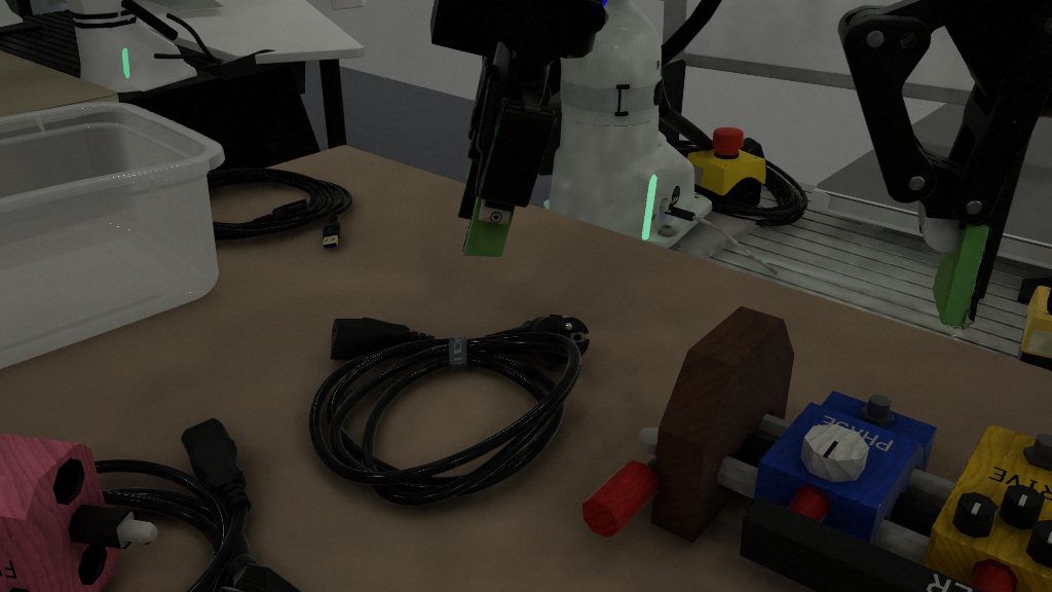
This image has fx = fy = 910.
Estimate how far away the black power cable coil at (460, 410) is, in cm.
53.4
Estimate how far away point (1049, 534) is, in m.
0.356
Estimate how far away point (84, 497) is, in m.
0.401
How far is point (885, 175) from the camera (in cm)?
28.6
